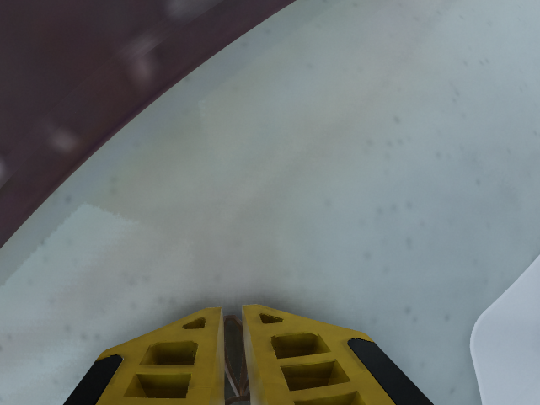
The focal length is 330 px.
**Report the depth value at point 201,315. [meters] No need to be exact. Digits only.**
0.08

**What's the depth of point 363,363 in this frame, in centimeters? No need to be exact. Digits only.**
6

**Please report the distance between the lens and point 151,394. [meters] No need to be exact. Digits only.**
0.06

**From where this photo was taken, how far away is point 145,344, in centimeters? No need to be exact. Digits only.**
6

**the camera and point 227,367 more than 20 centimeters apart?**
no

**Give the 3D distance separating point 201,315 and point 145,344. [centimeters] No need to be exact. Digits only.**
2

